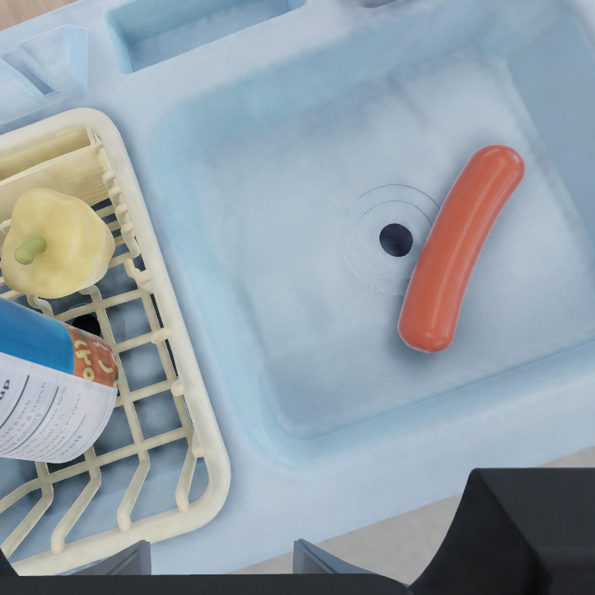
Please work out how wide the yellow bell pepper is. about 48 millimetres
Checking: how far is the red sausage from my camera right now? about 242 millimetres
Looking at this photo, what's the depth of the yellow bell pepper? about 205 millimetres
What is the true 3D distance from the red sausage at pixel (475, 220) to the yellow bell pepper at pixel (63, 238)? about 191 millimetres
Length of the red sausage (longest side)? about 110 millimetres
